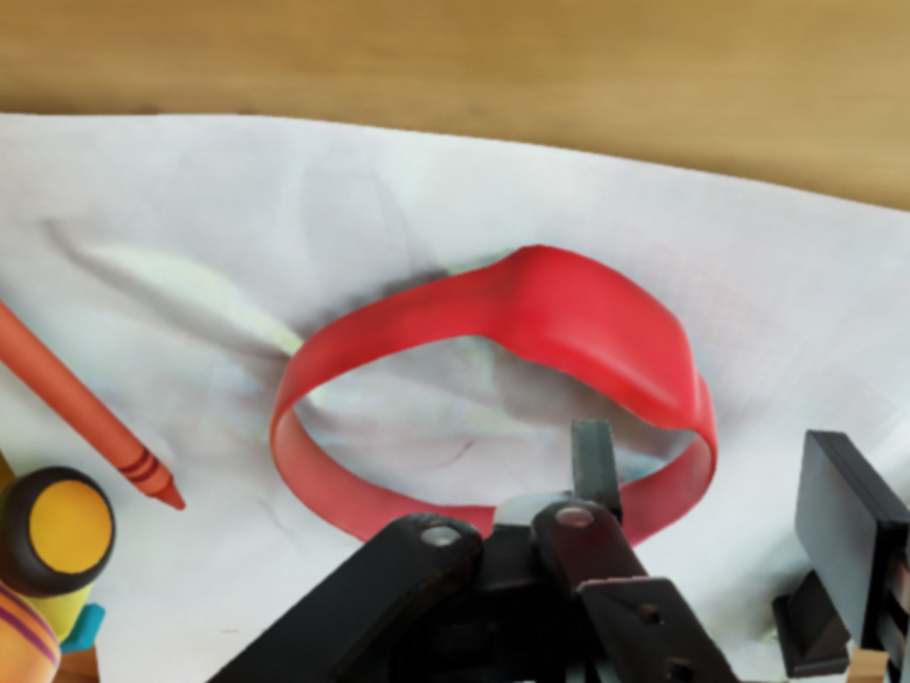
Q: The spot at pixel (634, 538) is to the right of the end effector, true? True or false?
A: false
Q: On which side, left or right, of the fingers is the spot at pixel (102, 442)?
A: left
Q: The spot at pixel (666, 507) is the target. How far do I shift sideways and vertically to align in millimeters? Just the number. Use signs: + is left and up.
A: 4, -15
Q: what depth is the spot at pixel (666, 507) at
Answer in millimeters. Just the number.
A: 188
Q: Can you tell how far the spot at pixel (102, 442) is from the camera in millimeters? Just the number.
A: 188
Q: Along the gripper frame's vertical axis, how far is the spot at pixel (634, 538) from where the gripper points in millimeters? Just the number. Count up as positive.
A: -23
